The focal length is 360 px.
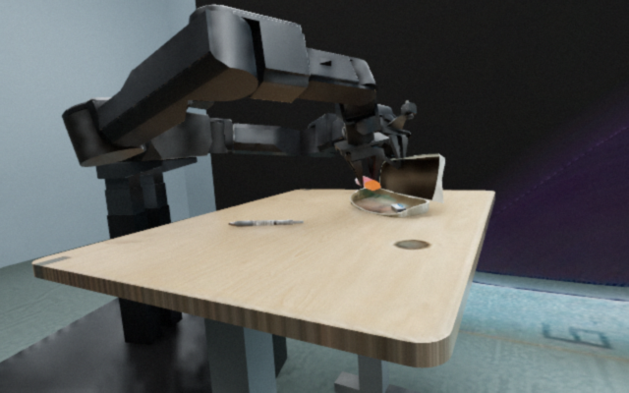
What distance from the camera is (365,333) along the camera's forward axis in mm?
284

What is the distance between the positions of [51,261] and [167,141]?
39.0 centimetres

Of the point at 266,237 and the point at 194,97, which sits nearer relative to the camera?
the point at 194,97

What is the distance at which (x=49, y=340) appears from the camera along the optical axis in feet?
3.32

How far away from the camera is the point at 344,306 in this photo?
1.092ft

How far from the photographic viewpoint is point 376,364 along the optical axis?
100.4 cm

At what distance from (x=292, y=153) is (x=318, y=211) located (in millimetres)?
433

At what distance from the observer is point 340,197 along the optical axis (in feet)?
3.22

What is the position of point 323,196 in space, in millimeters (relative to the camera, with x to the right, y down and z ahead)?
(26, 1, 1018)

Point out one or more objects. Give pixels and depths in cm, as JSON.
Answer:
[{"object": "pencil case", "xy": [406, 181], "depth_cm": 81.6}, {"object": "pen", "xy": [269, 222], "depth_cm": 68.4}]

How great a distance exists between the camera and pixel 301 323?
313mm

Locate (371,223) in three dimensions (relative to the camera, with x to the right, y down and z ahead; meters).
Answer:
(0.104, 0.049, 0.657)

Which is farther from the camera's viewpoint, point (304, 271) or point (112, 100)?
point (112, 100)

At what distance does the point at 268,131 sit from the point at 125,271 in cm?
73.6

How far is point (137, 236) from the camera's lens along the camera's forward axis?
667mm

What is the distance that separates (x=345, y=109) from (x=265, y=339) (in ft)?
1.42

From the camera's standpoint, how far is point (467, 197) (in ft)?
2.83

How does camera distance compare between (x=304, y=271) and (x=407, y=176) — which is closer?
(x=304, y=271)
